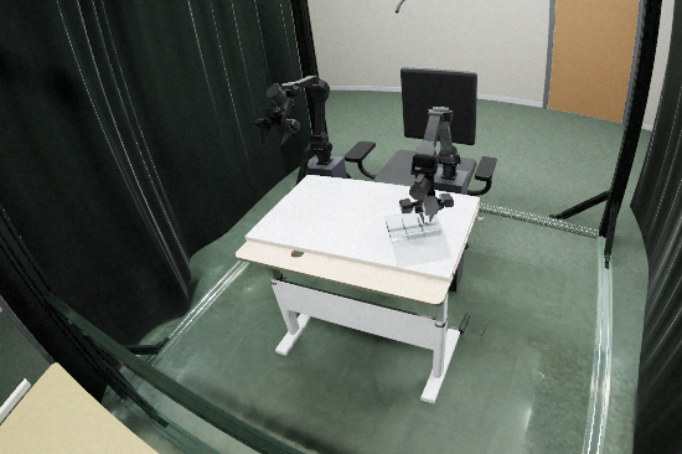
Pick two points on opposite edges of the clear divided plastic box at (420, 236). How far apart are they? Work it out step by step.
Real size ≈ 18.3 cm
Edges: (391, 243), (443, 231)
Size in pixels = √((443 − 391)² + (243 − 231)²) = 53 px
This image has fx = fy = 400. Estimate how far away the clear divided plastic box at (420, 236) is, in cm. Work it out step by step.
Distance = focal length × real size ÷ size in pixels = 400 × 18.3 ÷ 53 = 138.1 cm
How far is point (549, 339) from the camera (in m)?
1.766
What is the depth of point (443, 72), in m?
1.963
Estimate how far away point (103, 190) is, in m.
1.532
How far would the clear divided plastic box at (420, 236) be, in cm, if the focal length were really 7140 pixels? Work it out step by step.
Distance = focal length × real size ÷ size in pixels = 7140 × 18.3 ÷ 53 = 2465.3 cm
